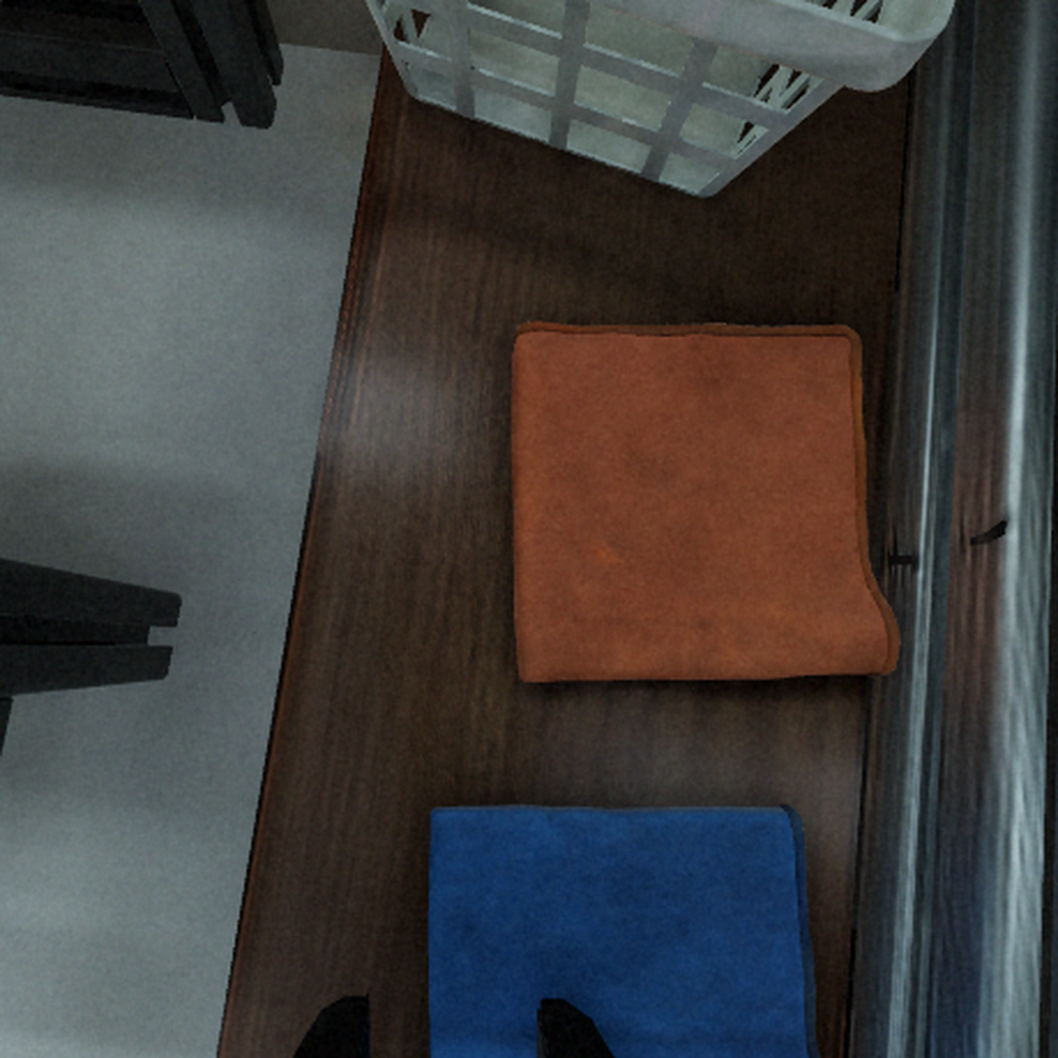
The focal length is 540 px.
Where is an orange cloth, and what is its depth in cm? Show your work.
Position in the image: (690, 561)
Edges: (703, 325), (707, 679)
Apparent size = √((707 − 703)² + (679 − 325)²) = 354 px
Physical size ≈ 10.1 cm
Depth = focal length × physical size ÷ apparent size = 540 × 10.1 ÷ 354 = 15.4 cm
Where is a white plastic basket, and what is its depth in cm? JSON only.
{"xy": [552, 74], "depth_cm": 17.4}
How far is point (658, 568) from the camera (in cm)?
15.2
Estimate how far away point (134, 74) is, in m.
0.250
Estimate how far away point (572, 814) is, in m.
0.146
